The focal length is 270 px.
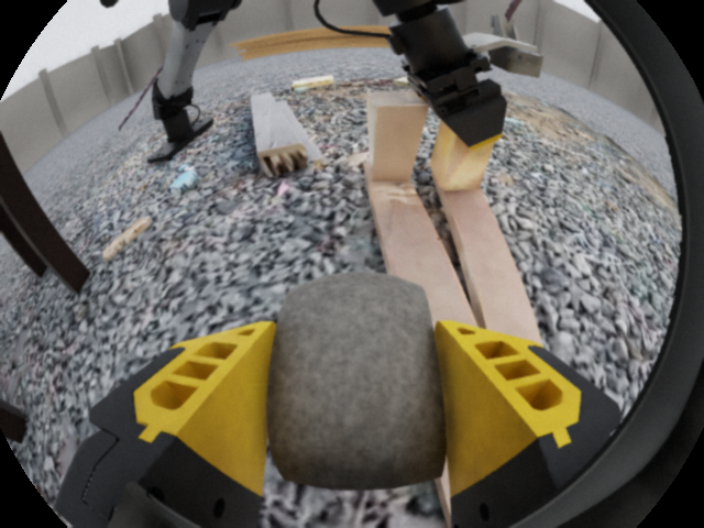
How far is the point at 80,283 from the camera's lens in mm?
215

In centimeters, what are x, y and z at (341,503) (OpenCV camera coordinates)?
(-0.6, 13.9, 11.2)

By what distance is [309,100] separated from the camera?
0.601 m

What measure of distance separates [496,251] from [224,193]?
0.326 metres

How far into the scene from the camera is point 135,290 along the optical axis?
0.217 metres

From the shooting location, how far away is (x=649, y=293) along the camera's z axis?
183mm

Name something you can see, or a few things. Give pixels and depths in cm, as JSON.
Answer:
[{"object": "small tan wood splinter", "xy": [135, 229], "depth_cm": 26.8}, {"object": "dark brown table", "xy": [74, 271], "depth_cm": 20.4}, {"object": "pale blue foam scrap", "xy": [189, 177], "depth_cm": 34.0}, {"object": "long grey beam", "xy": [274, 130], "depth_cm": 36.7}, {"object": "flecked cream block", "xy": [297, 84], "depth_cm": 68.3}]

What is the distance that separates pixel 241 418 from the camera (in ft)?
0.200

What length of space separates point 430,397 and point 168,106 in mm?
605

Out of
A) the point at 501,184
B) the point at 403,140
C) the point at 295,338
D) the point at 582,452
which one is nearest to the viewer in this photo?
the point at 582,452

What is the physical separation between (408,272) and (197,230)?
0.785 feet

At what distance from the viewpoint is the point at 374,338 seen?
83mm

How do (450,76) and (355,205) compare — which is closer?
(450,76)

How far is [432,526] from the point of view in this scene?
3.80 inches

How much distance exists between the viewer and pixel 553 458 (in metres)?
0.027

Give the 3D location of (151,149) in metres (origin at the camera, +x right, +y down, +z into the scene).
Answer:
(-0.514, -0.295, 0.505)

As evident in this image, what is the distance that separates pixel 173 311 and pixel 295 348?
0.184 metres

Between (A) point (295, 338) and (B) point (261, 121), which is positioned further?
(B) point (261, 121)
